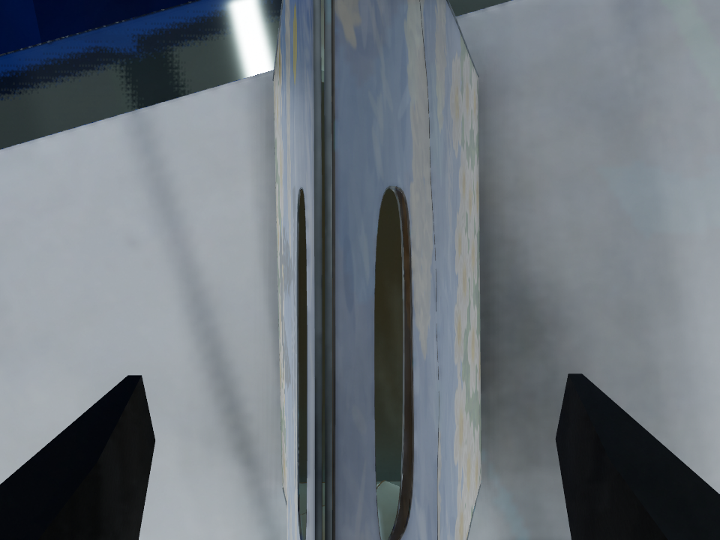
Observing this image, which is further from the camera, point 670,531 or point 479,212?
point 479,212

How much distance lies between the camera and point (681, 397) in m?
0.226

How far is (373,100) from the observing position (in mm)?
82

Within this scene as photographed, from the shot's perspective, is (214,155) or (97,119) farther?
(97,119)

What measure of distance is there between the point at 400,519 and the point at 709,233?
161 mm

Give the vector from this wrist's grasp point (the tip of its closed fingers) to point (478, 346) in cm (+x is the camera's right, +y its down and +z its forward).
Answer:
(3.5, 0.5, 13.3)

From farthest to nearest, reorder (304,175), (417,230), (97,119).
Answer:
1. (97,119)
2. (417,230)
3. (304,175)

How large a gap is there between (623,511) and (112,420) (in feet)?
0.160

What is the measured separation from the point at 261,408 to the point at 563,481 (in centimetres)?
15.2

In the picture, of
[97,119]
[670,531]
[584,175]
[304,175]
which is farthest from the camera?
[97,119]

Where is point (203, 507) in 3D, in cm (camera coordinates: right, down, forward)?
(-4.6, 7.1, 22.9)

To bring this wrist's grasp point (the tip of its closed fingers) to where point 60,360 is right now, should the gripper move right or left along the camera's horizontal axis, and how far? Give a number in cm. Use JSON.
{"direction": "left", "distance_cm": 8.8}

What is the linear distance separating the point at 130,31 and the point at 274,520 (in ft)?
0.602

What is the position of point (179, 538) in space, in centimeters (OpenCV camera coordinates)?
(-5.4, 8.0, 22.9)

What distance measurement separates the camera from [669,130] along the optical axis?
0.729 ft

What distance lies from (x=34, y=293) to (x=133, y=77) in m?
0.101

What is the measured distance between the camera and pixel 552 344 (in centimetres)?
22.6

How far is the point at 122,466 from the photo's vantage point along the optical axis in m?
0.077

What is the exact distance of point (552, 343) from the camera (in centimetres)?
22.6

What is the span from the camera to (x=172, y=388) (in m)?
0.227

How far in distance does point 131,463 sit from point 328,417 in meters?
0.024

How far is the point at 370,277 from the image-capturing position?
8.2cm

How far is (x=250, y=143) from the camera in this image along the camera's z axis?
223 mm

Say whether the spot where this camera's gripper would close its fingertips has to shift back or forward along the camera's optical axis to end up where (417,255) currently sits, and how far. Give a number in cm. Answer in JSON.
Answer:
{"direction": "forward", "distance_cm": 2.0}

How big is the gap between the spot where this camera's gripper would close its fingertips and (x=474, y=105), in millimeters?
139

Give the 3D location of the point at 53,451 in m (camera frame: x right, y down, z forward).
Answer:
(-0.028, 0.017, 0.071)
